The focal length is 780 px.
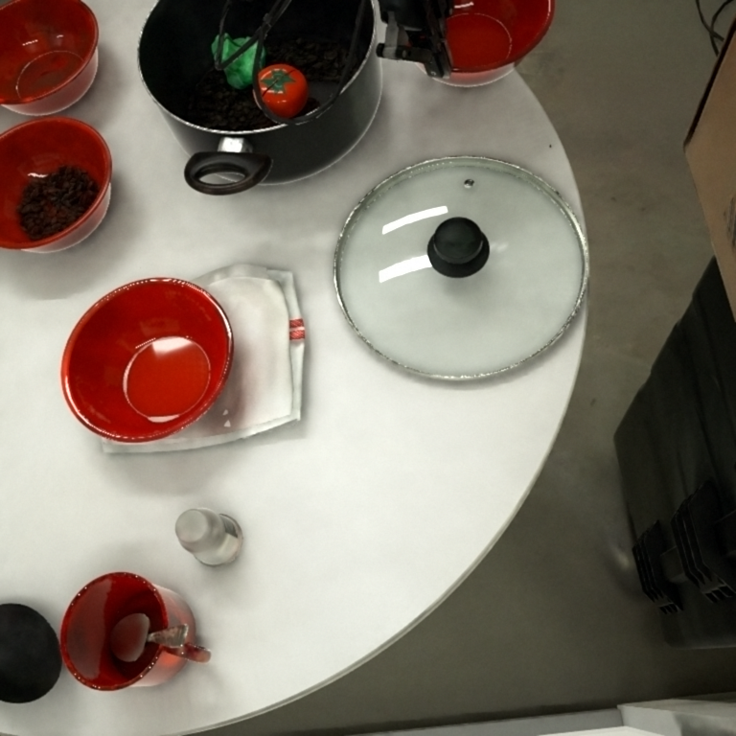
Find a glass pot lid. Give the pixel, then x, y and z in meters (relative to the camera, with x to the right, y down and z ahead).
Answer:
(468,241), at (0.092, -0.115, 0.715)

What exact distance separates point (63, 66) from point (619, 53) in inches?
50.52

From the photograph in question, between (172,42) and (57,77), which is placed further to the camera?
(57,77)

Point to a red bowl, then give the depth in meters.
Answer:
(208, 360), 0.762 meters

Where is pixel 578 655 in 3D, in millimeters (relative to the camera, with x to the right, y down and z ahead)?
(349, 476, 1297)

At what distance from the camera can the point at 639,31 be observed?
176.9 cm

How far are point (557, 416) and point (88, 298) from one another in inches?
19.23

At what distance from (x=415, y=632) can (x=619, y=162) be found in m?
1.039

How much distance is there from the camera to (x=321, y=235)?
0.808m

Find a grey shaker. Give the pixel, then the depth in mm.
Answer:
(214,531), 642 mm

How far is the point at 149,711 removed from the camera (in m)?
0.653

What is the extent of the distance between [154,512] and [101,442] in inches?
3.63

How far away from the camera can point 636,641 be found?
1294 mm

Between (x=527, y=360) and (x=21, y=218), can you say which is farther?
(x=21, y=218)

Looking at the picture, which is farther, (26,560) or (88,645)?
(26,560)

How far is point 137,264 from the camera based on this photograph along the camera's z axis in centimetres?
82.3

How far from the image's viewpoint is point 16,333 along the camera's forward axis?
2.657 feet

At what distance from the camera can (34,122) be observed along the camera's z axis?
2.757 feet

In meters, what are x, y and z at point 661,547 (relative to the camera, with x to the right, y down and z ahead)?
(0.413, 0.253, 1.099)

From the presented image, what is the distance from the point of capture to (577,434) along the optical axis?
1.437 meters
